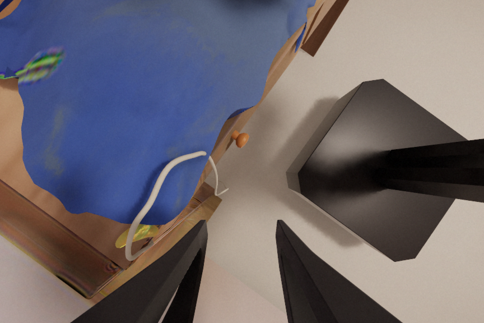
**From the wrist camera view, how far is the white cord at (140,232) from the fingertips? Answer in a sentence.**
Distance is 12 cm.

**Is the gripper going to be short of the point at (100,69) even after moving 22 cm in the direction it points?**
no

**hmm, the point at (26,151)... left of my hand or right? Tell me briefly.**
Left, I think.

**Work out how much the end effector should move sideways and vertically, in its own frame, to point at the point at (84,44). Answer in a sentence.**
Go 15 cm to the left and 11 cm up.

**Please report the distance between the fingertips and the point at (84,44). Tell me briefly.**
Around 23 cm to the point at (84,44).

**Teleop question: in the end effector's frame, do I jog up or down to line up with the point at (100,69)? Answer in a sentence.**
It's up in the gripper's frame.

